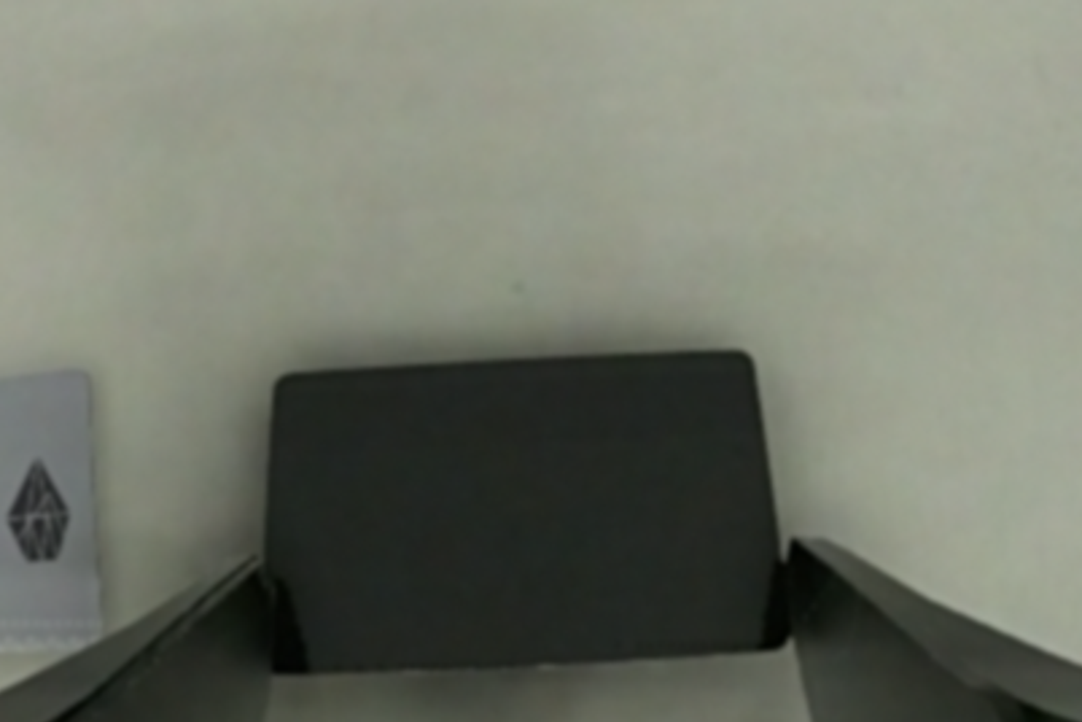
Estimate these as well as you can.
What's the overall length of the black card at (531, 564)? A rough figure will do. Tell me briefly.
I make the black card at (531, 564) about 0.09 m.
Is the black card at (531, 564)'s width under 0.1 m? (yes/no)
Yes.
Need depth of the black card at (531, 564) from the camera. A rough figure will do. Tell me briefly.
The camera is 0.16 m from the black card at (531, 564).
